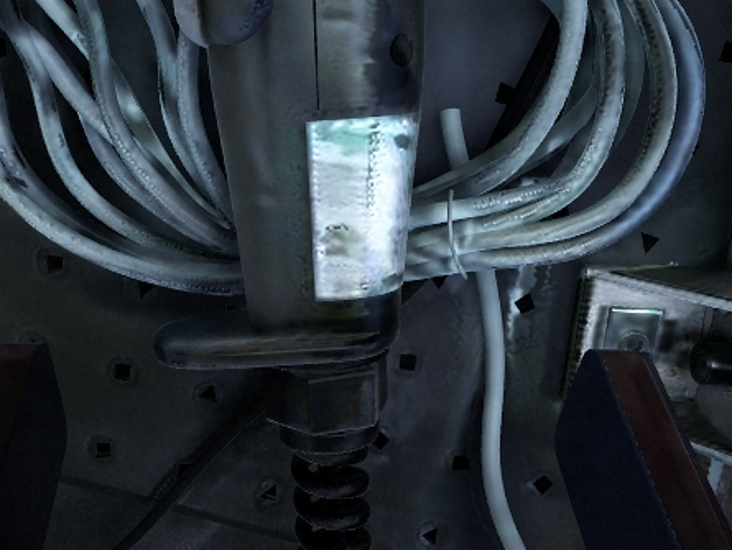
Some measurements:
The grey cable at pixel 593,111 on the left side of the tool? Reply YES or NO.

NO.

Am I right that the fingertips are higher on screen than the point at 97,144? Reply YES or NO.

NO.

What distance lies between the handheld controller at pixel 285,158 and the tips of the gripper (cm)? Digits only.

5.5

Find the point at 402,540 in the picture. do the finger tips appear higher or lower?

Higher.

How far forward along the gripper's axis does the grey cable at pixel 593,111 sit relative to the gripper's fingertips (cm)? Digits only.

8.9

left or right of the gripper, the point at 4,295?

left

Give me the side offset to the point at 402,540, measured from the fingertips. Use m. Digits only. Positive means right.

0.033

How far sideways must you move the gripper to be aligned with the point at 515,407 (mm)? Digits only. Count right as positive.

63

